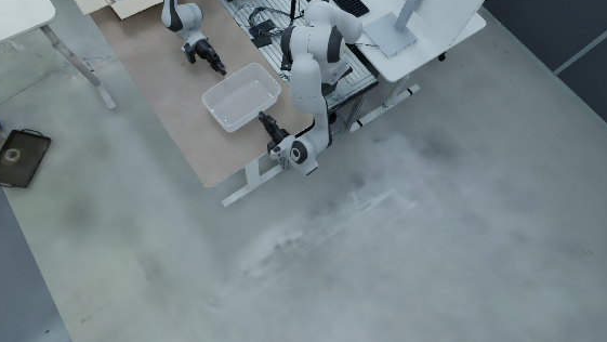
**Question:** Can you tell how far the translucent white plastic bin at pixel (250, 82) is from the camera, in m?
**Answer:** Estimated at 1.64 m.

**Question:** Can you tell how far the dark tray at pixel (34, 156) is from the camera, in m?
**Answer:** Estimated at 2.32 m.

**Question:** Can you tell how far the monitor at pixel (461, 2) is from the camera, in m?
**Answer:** Estimated at 1.56 m.

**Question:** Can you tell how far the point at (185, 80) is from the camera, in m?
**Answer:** Estimated at 1.62 m.

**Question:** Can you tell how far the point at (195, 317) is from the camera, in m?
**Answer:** Estimated at 2.08 m.

